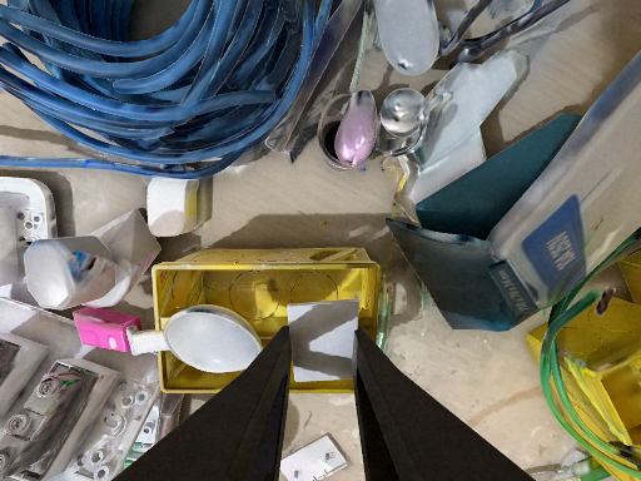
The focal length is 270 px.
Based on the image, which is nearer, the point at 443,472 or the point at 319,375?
the point at 443,472

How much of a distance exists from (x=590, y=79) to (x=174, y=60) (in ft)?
0.709

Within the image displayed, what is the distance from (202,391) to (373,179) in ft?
0.467

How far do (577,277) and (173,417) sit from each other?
0.782 feet

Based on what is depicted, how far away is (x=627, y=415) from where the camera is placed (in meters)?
0.180

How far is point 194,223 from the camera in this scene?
0.161 metres

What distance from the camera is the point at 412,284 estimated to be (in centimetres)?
16.9

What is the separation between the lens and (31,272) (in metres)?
0.112

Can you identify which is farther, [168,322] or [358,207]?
[358,207]

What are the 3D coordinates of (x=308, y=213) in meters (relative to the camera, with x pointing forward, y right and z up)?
(0.163, -0.007, 0.016)

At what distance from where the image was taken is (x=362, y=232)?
165mm

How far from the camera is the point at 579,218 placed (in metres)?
0.103

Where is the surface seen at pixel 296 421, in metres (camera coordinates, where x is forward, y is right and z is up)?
(0.182, -0.016, -0.122)

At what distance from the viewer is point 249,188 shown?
0.161 metres

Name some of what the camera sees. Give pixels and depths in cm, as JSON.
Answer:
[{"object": "white blank cover", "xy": [333, 352], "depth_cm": 10.4}, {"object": "white disc", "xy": [193, 343], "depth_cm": 11.0}]

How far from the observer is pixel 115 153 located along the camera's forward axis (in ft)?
0.379

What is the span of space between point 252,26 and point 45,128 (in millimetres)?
143

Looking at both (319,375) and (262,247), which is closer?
(319,375)
